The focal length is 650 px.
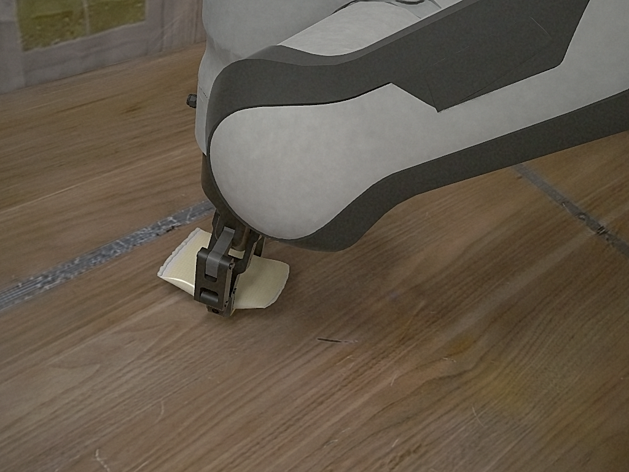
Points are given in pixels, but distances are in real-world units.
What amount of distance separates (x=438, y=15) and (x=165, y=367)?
0.409 metres

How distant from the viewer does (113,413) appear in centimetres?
51.6

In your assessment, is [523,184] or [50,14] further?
[523,184]

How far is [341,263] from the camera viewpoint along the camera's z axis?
0.666 meters

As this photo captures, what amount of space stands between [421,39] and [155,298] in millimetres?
428

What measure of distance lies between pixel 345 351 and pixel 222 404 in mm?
123

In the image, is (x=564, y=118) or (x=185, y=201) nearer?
(x=564, y=118)

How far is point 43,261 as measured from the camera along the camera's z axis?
59.9 centimetres

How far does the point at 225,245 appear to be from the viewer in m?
0.478

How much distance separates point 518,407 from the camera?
0.591 meters

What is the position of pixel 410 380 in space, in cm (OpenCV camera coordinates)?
(8.7, 13.0, 58.9)

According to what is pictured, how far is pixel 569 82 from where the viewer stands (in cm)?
21.0

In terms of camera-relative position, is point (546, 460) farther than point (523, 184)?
No

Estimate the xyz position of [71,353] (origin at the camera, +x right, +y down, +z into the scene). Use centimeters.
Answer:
(-20.2, 9.8, 54.3)

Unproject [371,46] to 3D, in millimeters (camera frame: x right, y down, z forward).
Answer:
(22, -72, 248)

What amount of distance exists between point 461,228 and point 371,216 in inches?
18.68

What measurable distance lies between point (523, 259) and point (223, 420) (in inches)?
14.98

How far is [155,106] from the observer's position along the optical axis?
0.775 meters

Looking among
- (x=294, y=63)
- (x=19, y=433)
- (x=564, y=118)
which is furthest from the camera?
(x=19, y=433)

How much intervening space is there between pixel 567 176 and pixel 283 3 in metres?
0.601

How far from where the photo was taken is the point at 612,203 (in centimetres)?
81.9

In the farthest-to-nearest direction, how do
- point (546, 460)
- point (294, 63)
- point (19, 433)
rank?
point (546, 460)
point (19, 433)
point (294, 63)

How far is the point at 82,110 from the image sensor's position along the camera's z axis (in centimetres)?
74.6
